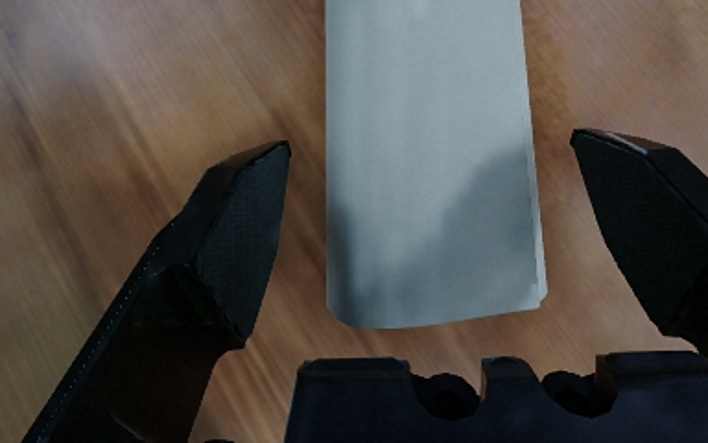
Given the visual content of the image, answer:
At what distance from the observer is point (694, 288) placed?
59mm

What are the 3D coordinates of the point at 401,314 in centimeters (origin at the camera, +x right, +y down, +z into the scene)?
(1.2, 2.0, 8.6)

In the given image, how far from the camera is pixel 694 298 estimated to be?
0.06 m

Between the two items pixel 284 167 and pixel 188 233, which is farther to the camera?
pixel 284 167

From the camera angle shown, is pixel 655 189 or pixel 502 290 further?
pixel 502 290

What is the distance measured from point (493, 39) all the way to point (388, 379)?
0.317ft

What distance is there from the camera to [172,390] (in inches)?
2.75

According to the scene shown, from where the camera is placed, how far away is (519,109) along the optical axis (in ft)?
0.31

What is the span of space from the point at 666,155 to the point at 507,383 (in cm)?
6.7

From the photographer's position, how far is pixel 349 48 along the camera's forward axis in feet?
0.29

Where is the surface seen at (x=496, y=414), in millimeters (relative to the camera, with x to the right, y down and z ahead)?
(11, 14, 28)

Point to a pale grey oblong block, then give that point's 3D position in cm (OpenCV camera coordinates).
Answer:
(402, 185), at (1.3, -1.0, 8.6)

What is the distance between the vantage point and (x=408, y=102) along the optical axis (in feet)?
0.28

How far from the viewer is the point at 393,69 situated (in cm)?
8.5

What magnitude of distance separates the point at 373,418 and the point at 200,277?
4.7 centimetres

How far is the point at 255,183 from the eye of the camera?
0.281ft

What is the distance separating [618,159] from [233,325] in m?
0.09

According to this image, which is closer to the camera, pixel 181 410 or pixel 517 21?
pixel 181 410
